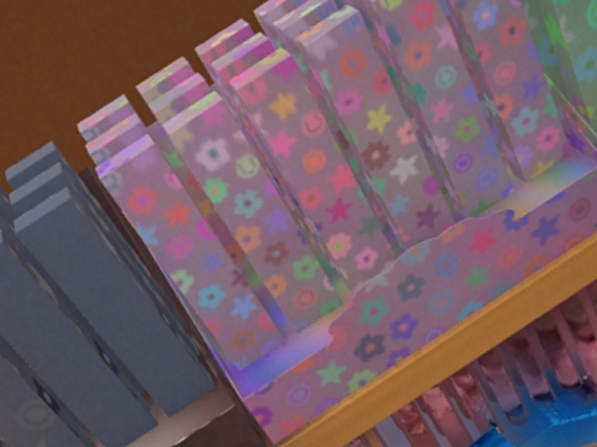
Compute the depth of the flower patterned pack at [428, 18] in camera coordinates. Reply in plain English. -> In this image, the depth of the flower patterned pack at [428, 18] is roughly 389 mm.
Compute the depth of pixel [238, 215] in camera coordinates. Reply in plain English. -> In this image, the depth of pixel [238, 215] is roughly 398 mm.
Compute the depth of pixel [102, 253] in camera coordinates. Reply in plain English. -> In this image, the depth of pixel [102, 253] is roughly 380 mm.
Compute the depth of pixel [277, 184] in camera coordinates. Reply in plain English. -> In this image, the depth of pixel [277, 184] is roughly 468 mm.
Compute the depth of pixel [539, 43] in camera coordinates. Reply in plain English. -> In this image, the depth of pixel [539, 43] is roughly 455 mm.
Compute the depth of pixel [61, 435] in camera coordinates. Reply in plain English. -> In this image, the depth of pixel [61, 435] is roughly 416 mm.
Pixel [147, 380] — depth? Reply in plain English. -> The depth of pixel [147, 380] is 420 mm.
